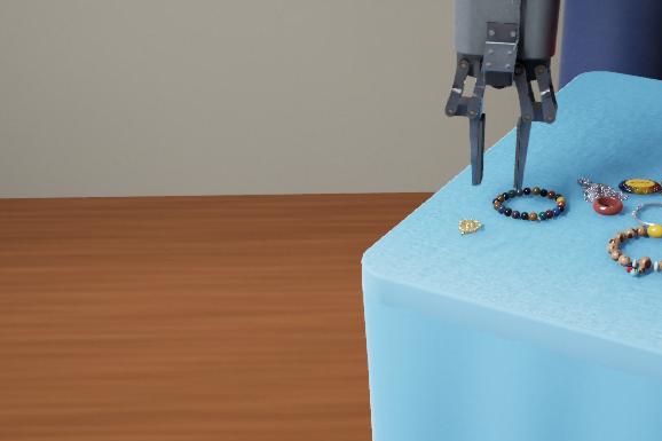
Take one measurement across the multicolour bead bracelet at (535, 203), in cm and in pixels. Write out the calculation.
Real size ≈ 6.9 cm
Opposite edges: (492, 203), (565, 203)
Size in pixels = 565 − 492 = 73 px
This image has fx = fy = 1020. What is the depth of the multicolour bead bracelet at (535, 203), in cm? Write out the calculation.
Distance = focal length × real size / size in pixels = 1020 × 6.9 / 73 = 96.4 cm
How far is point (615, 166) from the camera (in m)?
1.050
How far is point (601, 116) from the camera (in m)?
1.169
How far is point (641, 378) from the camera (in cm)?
78.3
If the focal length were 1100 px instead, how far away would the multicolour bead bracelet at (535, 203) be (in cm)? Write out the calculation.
Distance = focal length × real size / size in pixels = 1100 × 6.9 / 73 = 104.0 cm
